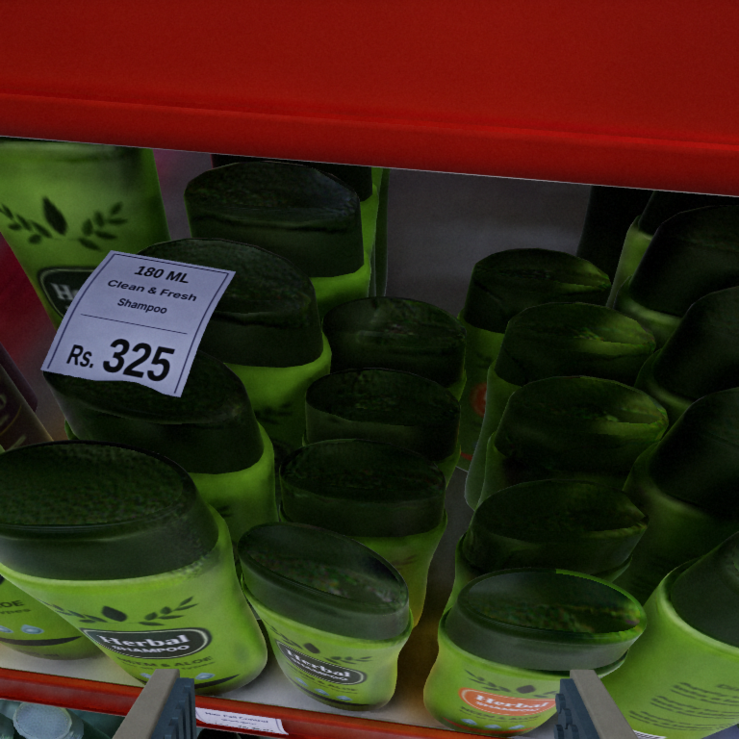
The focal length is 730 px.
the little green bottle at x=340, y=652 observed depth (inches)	9
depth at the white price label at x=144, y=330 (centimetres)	21
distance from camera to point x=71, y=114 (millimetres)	69
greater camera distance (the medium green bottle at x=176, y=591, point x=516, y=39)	medium green bottle at x=176, y=591
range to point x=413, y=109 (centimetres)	7
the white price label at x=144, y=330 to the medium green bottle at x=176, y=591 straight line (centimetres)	7
